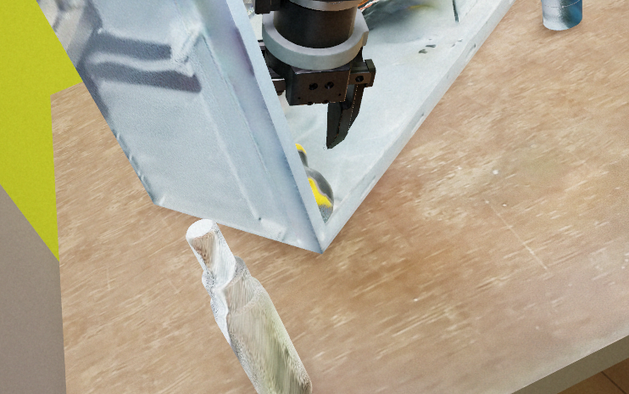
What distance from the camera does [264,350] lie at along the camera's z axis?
31.8cm

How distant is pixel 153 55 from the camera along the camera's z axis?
39.3 cm

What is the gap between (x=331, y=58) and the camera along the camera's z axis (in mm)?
388

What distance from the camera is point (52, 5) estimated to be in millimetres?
418

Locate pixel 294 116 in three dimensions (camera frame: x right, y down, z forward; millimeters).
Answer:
(-17, -69, 572)

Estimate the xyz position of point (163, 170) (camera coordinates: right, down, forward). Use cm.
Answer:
(-11.2, -2.0, 48.7)

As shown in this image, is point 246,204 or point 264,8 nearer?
point 264,8

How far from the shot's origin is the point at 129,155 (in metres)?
0.502

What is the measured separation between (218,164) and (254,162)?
3.7cm

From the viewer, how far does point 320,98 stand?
411 millimetres

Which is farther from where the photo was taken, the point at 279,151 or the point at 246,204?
the point at 246,204

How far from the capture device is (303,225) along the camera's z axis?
0.428 meters

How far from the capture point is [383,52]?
0.612 meters

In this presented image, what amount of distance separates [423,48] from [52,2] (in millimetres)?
319

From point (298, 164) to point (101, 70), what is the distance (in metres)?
0.152

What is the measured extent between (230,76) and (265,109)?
2.6 cm
